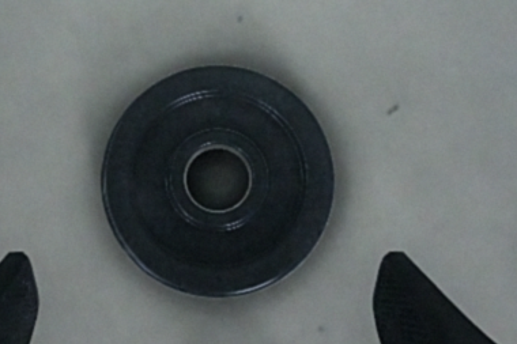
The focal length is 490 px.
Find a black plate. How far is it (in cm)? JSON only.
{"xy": [278, 170], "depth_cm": 19.4}
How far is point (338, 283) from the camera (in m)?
0.201
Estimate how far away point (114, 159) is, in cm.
19.2
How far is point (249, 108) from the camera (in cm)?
19.7
